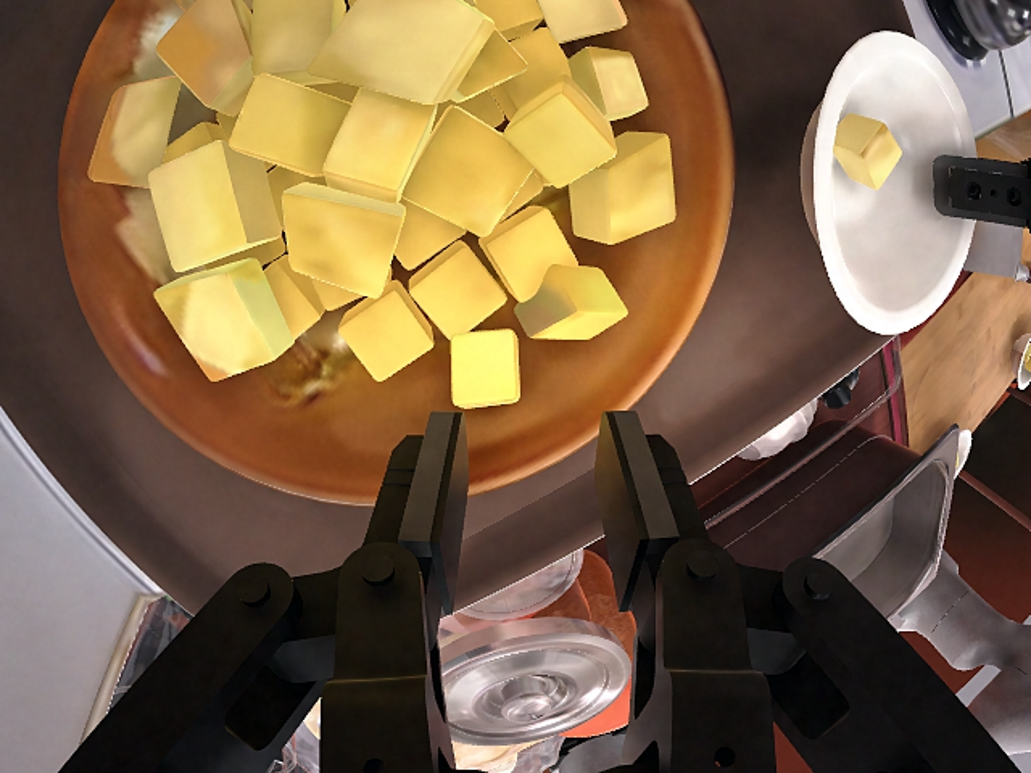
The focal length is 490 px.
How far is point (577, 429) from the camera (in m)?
0.150
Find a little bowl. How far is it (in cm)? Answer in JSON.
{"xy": [865, 234], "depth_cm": 14.1}
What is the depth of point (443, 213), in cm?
10.9
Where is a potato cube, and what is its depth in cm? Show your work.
Location: (474, 363)
Endpoints: (483, 330), (486, 405)
Size in pixels = √((486 - 483)² + (405 - 330)²) = 75 px
Actual size ≈ 2.0 cm
Distance = focal length × actual size / size in pixels = 490 × 2.0 / 75 = 13.1 cm
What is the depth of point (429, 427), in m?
0.096
